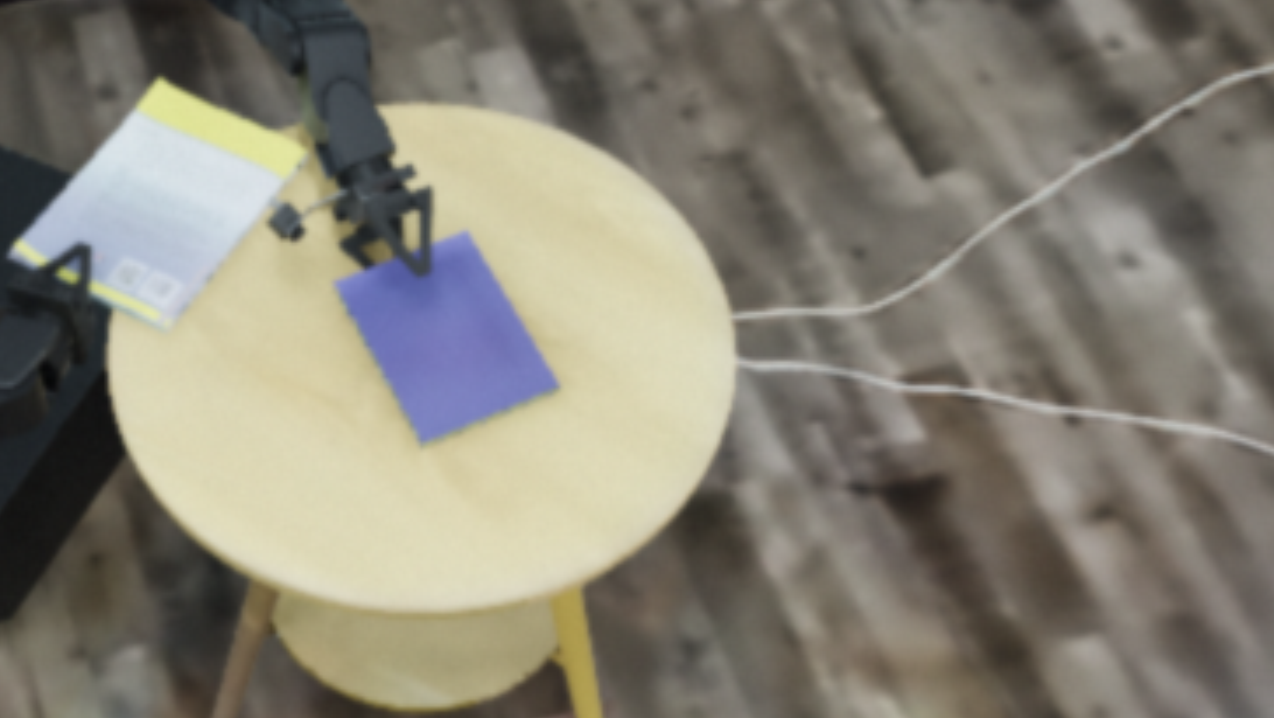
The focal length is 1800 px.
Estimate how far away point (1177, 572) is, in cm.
244.1
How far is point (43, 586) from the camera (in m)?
2.43
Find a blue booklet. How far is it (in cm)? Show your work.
Pixel: (435, 369)
Opposite edges: (378, 374), (509, 301)
Size in the image = √((509 - 378)² + (374 - 301)²) = 150 px
Real size ≈ 15.1 cm
Depth = focal length · real size / size in the image = 1800 · 15.1 / 150 = 181.2 cm
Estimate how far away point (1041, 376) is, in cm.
261.0
